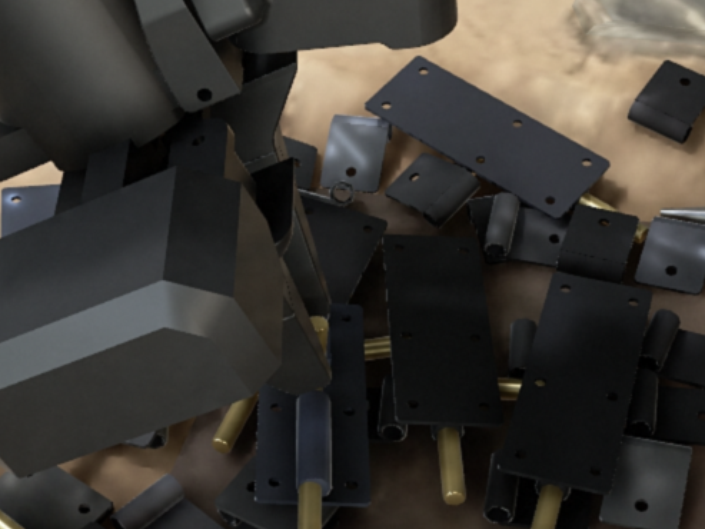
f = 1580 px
Length of the straight line joining the hinge keeper at <692, 366> and the rectangular metal plate at <588, 355>? -> Approximately 31 mm.
In the actual world, point <355, 30> is how far from point <607, 451>? -> Around 140 mm, point to point.
How far away does the rectangular metal plate at <588, 355> sit from the point where this was shot? -> The camera is 422 mm from the rectangular metal plate at <588, 355>.
distance camera the hinge keeper at <692, 366> -> Somewhere near 431 mm.
